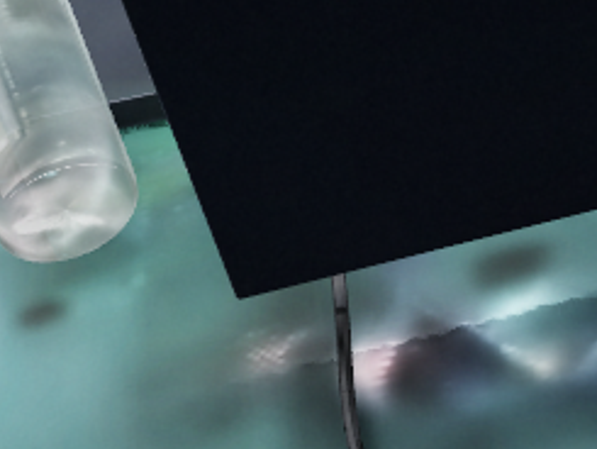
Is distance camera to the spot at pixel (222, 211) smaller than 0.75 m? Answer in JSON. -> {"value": false}
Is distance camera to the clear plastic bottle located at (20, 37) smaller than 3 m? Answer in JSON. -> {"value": true}
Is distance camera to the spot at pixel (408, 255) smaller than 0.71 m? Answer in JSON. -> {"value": false}
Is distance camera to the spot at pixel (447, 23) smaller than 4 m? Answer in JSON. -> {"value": true}
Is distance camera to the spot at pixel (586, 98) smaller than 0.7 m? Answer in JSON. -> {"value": false}
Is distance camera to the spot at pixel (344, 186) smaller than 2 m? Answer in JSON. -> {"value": true}
